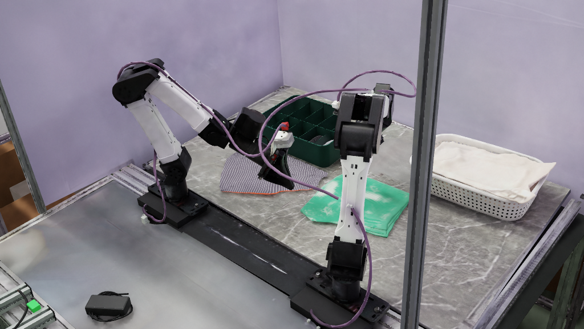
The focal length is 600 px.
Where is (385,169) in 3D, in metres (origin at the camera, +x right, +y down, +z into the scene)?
(0.289, 0.015, 1.850)

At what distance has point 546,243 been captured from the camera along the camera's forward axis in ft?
5.141

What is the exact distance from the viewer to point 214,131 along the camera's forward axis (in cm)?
156.7

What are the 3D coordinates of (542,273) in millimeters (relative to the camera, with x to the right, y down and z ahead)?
(646, 281, 1545)

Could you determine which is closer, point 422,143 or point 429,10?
point 429,10

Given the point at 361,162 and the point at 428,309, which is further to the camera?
the point at 428,309

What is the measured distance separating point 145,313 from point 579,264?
51.48 inches

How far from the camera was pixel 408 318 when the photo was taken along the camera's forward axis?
0.845 metres

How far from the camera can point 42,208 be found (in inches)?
68.78

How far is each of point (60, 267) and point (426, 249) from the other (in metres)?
0.943

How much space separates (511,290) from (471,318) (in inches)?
6.23

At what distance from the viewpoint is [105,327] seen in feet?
4.499

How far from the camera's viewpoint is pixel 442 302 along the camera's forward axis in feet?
4.548

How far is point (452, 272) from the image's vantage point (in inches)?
57.67

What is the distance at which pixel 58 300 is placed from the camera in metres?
1.449

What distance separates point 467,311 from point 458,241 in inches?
9.45

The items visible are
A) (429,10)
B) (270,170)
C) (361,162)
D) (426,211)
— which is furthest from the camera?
(270,170)

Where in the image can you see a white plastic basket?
(542, 180)
